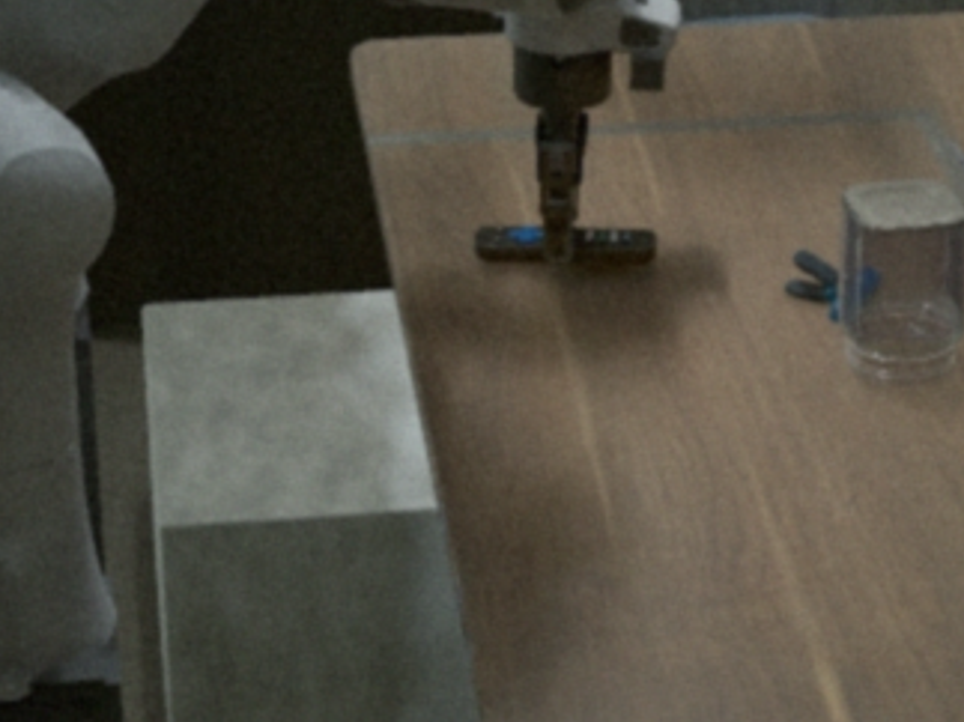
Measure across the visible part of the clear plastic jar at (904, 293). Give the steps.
Physical span ≈ 14.9 cm
Edge pixels: (904, 179), (904, 384)
Span in the image = 384 − 179 = 205 px
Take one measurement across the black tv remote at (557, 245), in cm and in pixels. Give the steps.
Physical span ≈ 13.9 cm
Edge pixels: (474, 243), (656, 249)
Span in the image = √((656 − 474)² + (249 − 243)²) = 182 px
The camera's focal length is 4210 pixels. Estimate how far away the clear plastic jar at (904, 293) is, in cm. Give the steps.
Depth = focal length × physical span ÷ span in the image = 4210 × 14.9 ÷ 205 = 306.0 cm
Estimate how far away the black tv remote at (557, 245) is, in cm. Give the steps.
Depth = focal length × physical span ÷ span in the image = 4210 × 13.9 ÷ 182 = 321.5 cm
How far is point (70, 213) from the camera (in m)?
2.488
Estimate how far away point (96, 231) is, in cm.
250.9
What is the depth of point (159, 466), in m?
4.152
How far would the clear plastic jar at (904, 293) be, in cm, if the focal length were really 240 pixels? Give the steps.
Depth = focal length × physical span ÷ span in the image = 240 × 14.9 ÷ 205 = 17.4 cm
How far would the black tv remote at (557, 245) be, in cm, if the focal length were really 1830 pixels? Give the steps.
Depth = focal length × physical span ÷ span in the image = 1830 × 13.9 ÷ 182 = 139.8 cm
